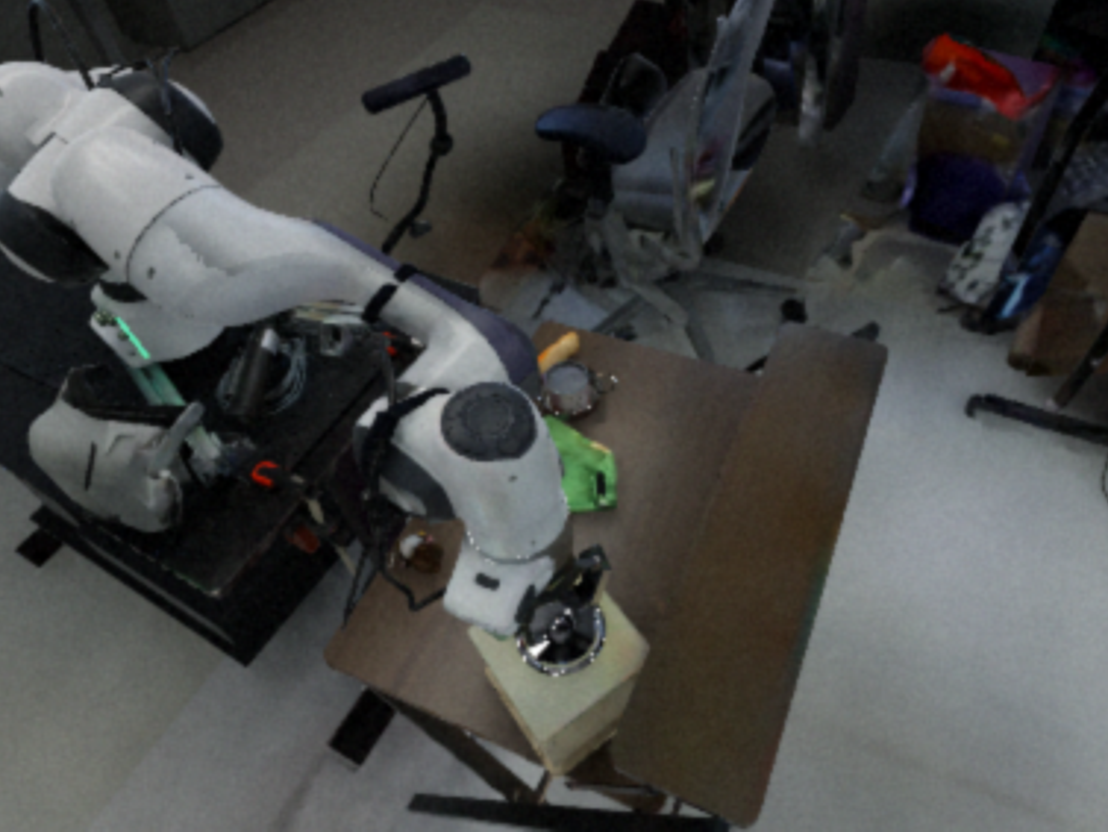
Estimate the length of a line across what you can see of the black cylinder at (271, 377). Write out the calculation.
Real size ≈ 10.4 cm
Edges: (232, 360), (300, 390)
Size in pixels = √((300 - 232)² + (390 - 360)²) = 74 px
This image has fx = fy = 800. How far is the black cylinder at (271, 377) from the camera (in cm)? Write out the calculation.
Distance = focal length × real size / size in pixels = 800 × 10.4 / 74 = 112.4 cm
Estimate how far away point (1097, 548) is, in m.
1.72
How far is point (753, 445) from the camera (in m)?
0.98
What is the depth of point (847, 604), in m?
1.70
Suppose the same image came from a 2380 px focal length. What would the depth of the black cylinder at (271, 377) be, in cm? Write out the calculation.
Distance = focal length × real size / size in pixels = 2380 × 10.4 / 74 = 334.5 cm
